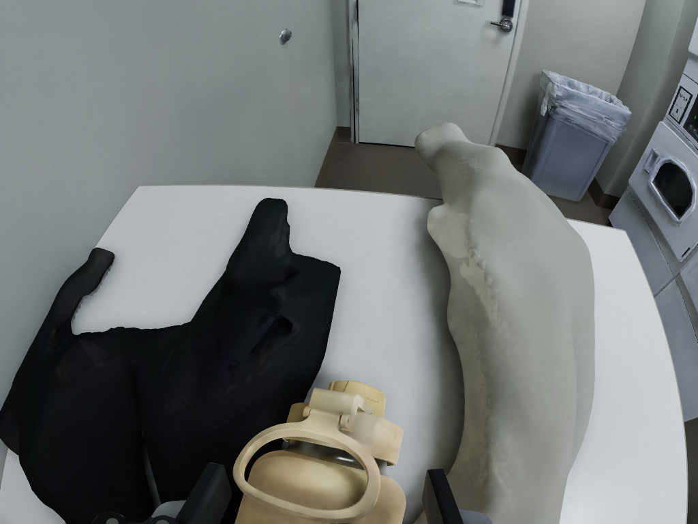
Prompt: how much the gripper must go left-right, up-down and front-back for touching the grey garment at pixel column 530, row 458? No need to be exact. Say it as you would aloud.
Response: twelve centimetres to the right, two centimetres down, one centimetre forward

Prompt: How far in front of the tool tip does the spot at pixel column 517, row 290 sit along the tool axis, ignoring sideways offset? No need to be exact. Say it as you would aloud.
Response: eight centimetres

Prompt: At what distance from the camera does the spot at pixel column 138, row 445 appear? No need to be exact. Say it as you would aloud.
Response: eighteen centimetres

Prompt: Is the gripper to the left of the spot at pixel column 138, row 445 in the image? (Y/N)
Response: N

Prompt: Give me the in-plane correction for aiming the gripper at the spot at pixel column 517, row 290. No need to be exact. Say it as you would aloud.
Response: thirteen centimetres to the right, seven centimetres up

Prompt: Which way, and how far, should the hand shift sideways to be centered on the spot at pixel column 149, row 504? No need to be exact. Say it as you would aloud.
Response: fourteen centimetres to the left

